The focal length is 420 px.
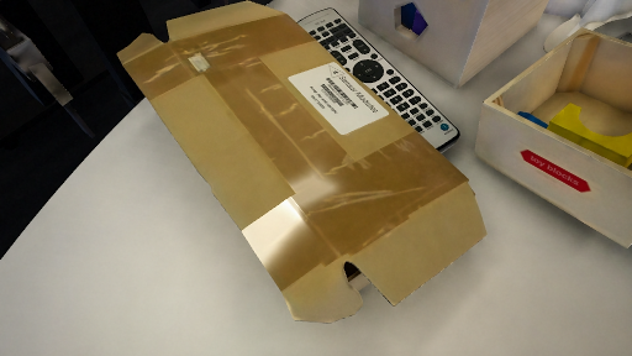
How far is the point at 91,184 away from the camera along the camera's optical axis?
1.217 feet

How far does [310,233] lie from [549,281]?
0.190 m

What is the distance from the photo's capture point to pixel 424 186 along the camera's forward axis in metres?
0.295

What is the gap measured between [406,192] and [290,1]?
1.015 feet

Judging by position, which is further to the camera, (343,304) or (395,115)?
(395,115)

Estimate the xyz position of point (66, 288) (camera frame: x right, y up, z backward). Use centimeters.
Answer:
(-19.3, -8.5, -32.3)

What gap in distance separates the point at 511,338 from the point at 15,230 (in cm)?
133.2

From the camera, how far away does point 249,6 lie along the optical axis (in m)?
0.413

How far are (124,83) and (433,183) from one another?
0.443 m

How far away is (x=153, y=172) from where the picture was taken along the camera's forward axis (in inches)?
14.78

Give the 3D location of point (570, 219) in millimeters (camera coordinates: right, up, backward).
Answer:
(205, -33, -338)

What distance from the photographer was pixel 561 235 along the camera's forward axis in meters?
0.331

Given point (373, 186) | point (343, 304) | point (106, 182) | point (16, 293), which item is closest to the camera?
point (343, 304)

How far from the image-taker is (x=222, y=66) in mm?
348

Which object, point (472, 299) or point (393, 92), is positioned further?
point (393, 92)

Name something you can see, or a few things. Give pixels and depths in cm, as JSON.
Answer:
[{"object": "brown cardboard box", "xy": [277, 95], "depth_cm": 33.3}]

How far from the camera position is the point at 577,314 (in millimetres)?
300

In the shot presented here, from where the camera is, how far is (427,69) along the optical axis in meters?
0.425
